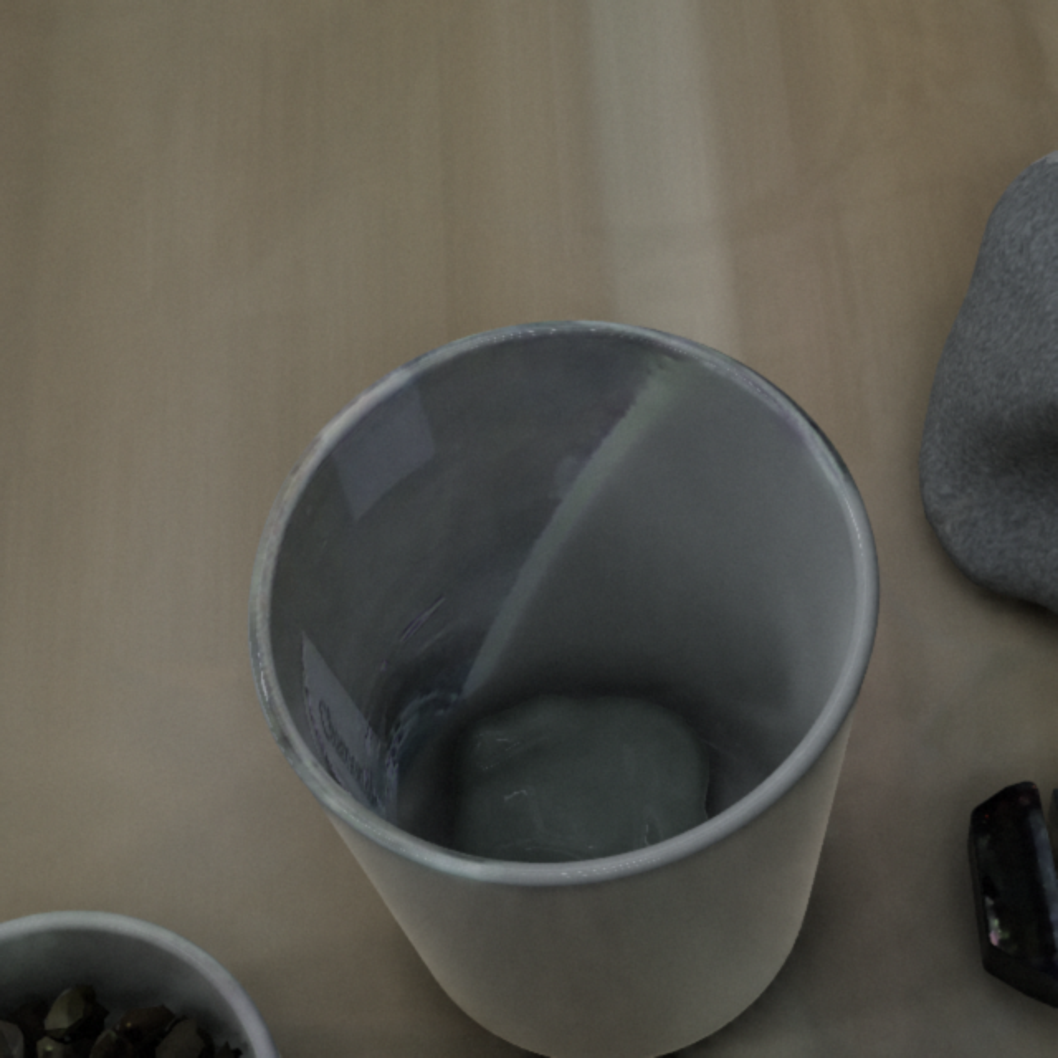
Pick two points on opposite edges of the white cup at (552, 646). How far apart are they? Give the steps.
Physical span ≈ 12.7 cm
Edges: (460, 1008), (635, 325)
Span in pixels = √((635 - 460)² + (1008 - 325)²) = 705 px
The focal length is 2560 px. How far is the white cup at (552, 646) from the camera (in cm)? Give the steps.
Depth = focal length × physical span / span in pixels = 2560 × 12.7 / 705 = 46.1 cm
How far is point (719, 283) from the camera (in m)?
0.57
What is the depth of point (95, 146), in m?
0.61
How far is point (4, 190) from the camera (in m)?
0.60
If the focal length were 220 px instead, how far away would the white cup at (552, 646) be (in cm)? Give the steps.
Depth = focal length × physical span / span in pixels = 220 × 12.7 / 705 = 4.0 cm
